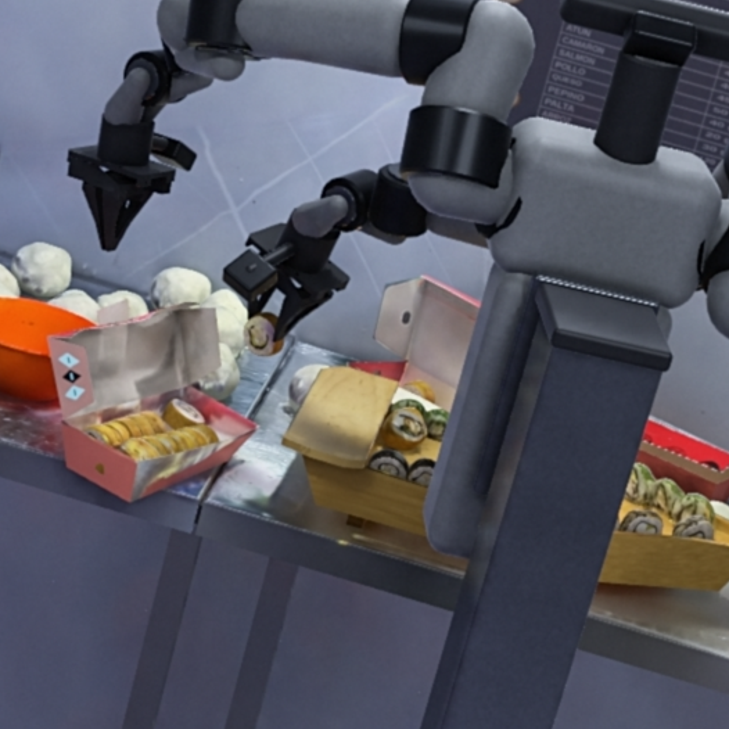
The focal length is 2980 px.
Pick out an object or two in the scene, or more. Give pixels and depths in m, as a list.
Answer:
- open red box (97,372): 3.142 m
- rice ball (29,272): 3.541 m

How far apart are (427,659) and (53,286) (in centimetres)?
68.1

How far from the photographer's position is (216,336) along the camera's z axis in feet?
10.617

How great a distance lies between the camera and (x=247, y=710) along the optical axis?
3721mm

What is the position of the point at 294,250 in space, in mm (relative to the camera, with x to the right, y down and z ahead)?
(-73, -119, 3115)

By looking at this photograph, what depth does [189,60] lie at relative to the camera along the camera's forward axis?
2.876 metres

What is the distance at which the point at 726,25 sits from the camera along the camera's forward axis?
2.693 m

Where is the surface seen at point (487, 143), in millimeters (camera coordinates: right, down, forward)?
(110, -198, 2684)

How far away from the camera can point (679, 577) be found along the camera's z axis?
10.311 feet

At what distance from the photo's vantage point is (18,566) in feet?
12.489

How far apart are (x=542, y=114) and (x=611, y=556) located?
649 millimetres

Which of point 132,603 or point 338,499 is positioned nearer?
point 338,499

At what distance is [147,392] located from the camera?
10.503 feet

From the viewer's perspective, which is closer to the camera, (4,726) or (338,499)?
(338,499)

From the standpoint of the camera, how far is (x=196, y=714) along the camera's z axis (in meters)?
3.834

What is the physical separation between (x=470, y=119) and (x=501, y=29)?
8.8cm

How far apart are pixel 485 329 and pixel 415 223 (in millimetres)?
313
